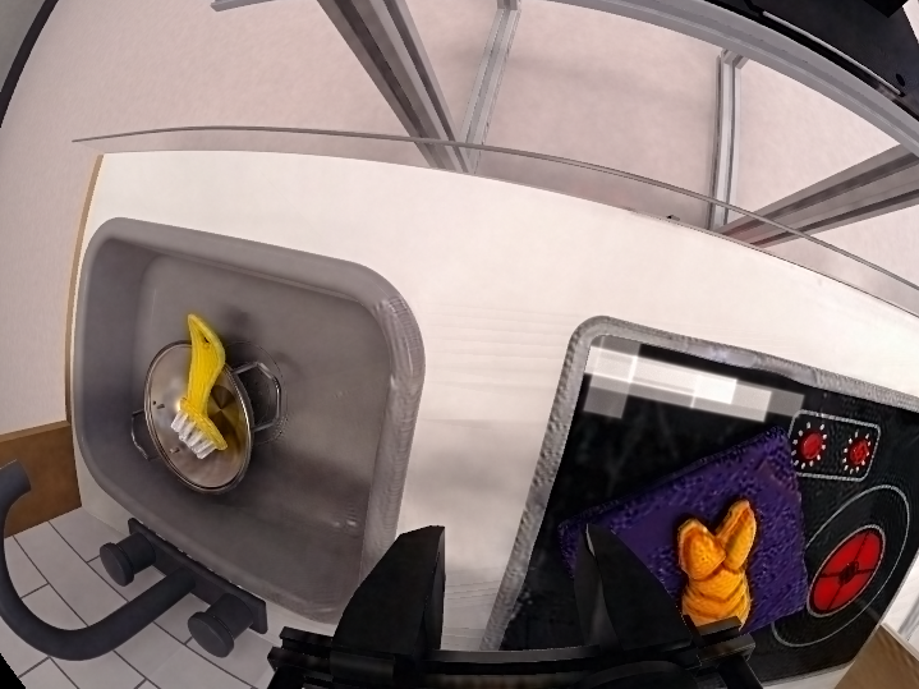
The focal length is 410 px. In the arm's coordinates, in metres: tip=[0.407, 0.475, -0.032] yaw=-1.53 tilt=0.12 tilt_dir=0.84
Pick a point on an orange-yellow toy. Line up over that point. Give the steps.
Orange-yellow toy: at (722, 573)
Going straight down, the gripper lands at: (514, 488)
Offset right in the picture ~ 0.079 m
Offset up in the picture ~ -0.027 m
Picture right, in the arm's axes = (cos(yaw), sin(yaw)) = (cos(-1.53), sin(-1.53)) = (0.041, -0.999)
Picture up, in the arm's axes = (-sin(yaw), cos(yaw)) = (0.999, 0.041)
Move = offset right * picture right + offset up * picture up = 0.079 * (0.041, -0.999) + (-0.027) * (0.999, 0.041) = (-0.024, -0.080) m
Goal = tip + move = (0.407, 0.475) + (-0.024, -0.080) = (0.383, 0.395) m
Length of the move = sqrt((-0.024)**2 + (-0.080)**2) = 0.084 m
Lined up before the move (within 0.02 m)? 0.084 >= 0.02, so no
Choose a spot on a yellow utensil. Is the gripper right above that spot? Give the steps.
Yellow utensil: at (200, 389)
Going straight down, the gripper lands at: (514, 488)
Offset right in the picture ~ -0.174 m
Offset up in the picture ~ 0.028 m
Picture right, in the arm's axes = (cos(yaw), sin(yaw)) = (cos(-1.53), sin(-1.53)) = (0.041, -0.999)
Picture up, in the arm's axes = (-sin(yaw), cos(yaw)) = (0.999, 0.041)
Move = offset right * picture right + offset up * picture up = -0.174 * (0.041, -0.999) + 0.028 * (0.999, 0.041) = (0.021, 0.175) m
Goal = tip + move = (0.407, 0.475) + (0.021, 0.175) = (0.428, 0.650) m
Length of the move = sqrt(0.021**2 + 0.175**2) = 0.176 m
Lined up (within 0.02 m)? 0.176 >= 0.02, so no
